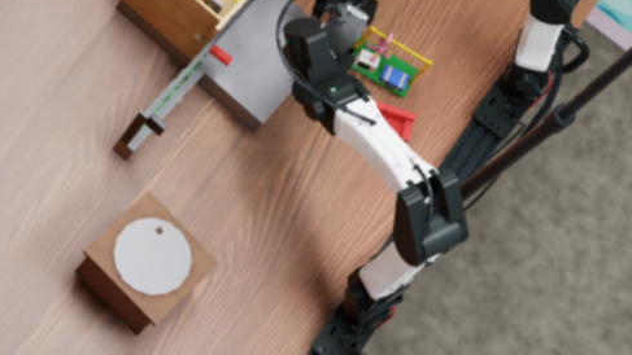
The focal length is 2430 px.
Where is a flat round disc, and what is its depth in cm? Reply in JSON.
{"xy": [153, 272], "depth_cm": 368.0}
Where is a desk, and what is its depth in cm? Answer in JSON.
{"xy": [157, 306], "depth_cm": 366.9}
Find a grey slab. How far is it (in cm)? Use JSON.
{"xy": [236, 86], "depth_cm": 388.6}
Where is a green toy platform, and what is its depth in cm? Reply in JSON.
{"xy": [413, 73], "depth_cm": 401.9}
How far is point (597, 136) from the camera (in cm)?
493.1
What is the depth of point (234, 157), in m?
3.905
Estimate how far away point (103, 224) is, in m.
3.811
